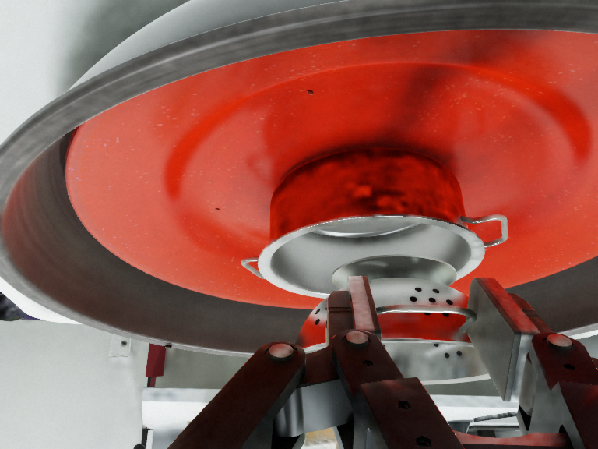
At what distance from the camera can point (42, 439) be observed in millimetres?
1569

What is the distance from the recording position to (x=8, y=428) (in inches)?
61.28

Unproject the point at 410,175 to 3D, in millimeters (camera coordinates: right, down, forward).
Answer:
(44, -19, 191)

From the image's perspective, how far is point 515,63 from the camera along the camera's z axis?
0.469ft

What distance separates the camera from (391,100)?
17.4cm

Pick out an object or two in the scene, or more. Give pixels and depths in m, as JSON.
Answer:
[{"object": "container", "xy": [384, 202], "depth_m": 0.183}]

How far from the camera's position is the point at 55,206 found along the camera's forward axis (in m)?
0.206

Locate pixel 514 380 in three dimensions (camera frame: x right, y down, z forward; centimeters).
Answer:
(5.8, 4.2, 13.0)

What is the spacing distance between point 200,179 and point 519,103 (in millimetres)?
135

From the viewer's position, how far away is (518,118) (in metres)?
0.184

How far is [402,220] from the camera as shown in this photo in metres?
0.179

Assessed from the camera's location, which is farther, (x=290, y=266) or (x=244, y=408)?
(x=290, y=266)

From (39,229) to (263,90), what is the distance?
11.3cm

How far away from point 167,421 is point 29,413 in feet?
1.789

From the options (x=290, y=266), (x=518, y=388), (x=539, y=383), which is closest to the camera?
(x=539, y=383)

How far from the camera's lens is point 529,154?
20.6cm

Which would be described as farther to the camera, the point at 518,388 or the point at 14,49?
the point at 14,49

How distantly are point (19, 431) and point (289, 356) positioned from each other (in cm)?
181.8
